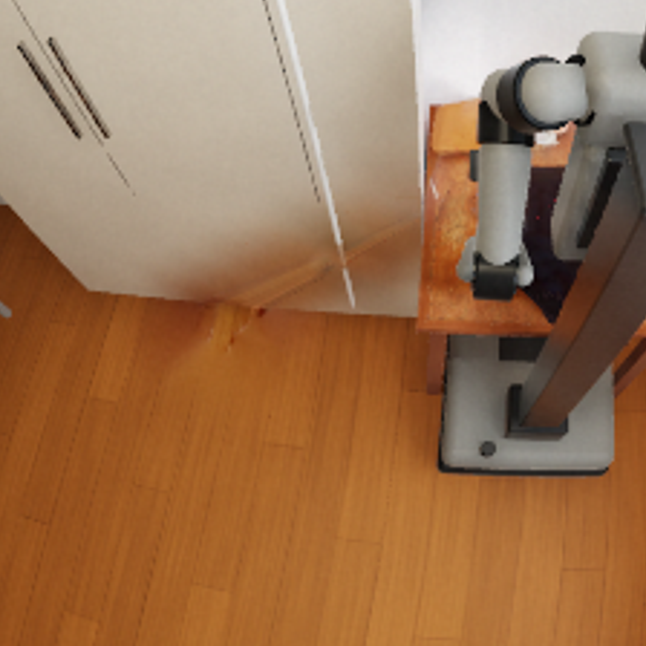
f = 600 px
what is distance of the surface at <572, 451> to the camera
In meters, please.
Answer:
Looking through the camera, the surface at <572, 451> is about 1.46 m away.
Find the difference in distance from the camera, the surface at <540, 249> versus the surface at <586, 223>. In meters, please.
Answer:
Subtracting the depth of the surface at <586, 223> from that of the surface at <540, 249> gives 0.47 m.
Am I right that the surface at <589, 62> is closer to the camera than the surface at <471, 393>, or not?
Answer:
yes
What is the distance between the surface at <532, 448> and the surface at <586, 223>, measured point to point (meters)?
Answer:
The 3D distance between the surface at <532, 448> and the surface at <586, 223> comes to 0.83 m.
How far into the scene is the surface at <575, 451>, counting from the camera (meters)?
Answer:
Relative to the camera, the surface at <575, 451> sits at a depth of 1.46 m.
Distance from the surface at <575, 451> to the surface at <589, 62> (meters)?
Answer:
The real-world distance between the surface at <589, 62> and the surface at <575, 451> is approximately 1.11 m.
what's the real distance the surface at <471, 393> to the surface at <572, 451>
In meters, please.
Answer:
Measured in 3D, the distance from the surface at <471, 393> to the surface at <572, 451> is 0.32 m.
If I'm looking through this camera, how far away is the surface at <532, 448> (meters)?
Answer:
The surface at <532, 448> lies at roughly 1.48 m from the camera.
